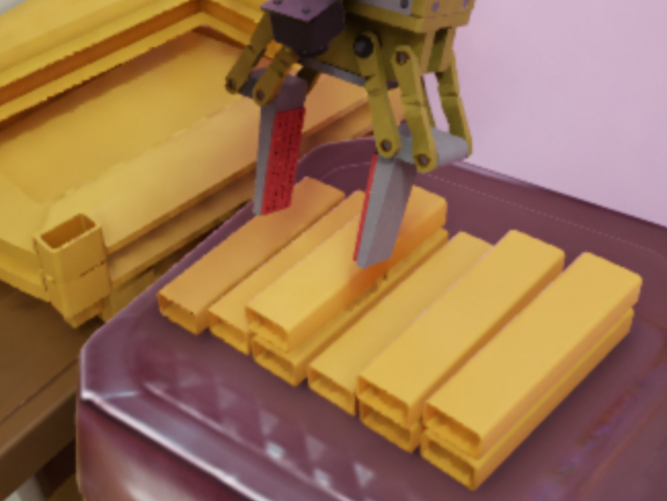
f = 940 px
Need depth of point x=395, y=155 from the camera.
424 mm.
What's the depth of point x=626, y=13 in this frame?
710 mm.
From where this photo was taken, how far away is point x=509, y=276?
505 mm.
What's the front-to-back distance from the loose yellow post at x=581, y=313 to point x=600, y=25, relative to the camera?
243 mm.
Could you estimate how much farther point x=349, y=204 is from the camera than point x=610, y=456?
122 mm.
